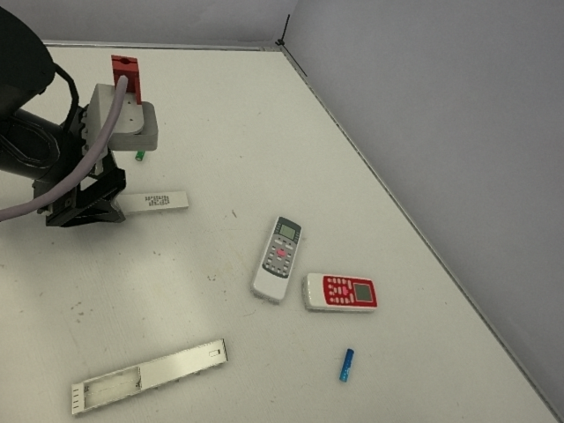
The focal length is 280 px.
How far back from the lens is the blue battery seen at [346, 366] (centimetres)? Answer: 39.5 centimetres
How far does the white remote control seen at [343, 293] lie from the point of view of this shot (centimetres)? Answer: 43.8 centimetres
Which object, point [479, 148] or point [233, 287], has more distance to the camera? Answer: point [479, 148]
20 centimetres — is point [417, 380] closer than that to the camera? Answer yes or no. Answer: no
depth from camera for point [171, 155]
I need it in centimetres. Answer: 46.3 centimetres
